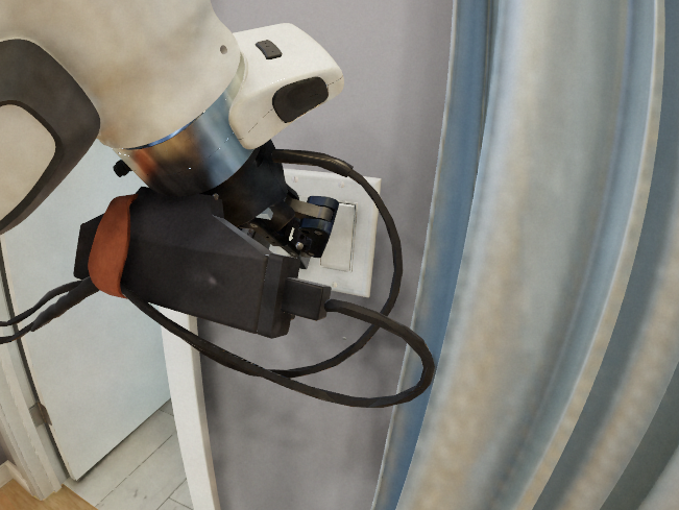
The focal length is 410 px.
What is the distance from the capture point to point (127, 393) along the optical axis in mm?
1452

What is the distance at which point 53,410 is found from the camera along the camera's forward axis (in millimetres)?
1077

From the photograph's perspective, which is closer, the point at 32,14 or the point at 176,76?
the point at 32,14

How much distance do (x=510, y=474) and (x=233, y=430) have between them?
1.228 feet

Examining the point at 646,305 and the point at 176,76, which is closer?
the point at 176,76

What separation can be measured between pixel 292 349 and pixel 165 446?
140.8 cm

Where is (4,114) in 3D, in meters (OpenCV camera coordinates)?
(-0.115, -0.049, 0.103)

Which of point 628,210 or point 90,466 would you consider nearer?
point 628,210

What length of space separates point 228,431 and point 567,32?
56.6 cm

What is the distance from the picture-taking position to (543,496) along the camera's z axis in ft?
1.02

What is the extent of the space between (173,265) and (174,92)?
0.08m

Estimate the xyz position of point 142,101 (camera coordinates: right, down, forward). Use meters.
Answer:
(-0.082, -0.064, 0.150)

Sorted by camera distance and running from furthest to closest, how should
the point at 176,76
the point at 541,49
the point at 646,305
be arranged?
1. the point at 646,305
2. the point at 541,49
3. the point at 176,76

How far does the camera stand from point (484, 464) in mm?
266

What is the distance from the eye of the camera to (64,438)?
112.1cm

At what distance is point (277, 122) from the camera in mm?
209

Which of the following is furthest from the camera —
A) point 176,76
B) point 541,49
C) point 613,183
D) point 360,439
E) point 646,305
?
point 360,439

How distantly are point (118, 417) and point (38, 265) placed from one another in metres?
0.75

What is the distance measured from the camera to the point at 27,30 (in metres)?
0.10

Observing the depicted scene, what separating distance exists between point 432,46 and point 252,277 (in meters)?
0.26

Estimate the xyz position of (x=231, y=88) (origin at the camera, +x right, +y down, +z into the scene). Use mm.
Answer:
(-51, -79, 178)

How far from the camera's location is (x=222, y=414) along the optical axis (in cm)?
50.9

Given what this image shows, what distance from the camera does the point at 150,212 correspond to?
0.21 metres
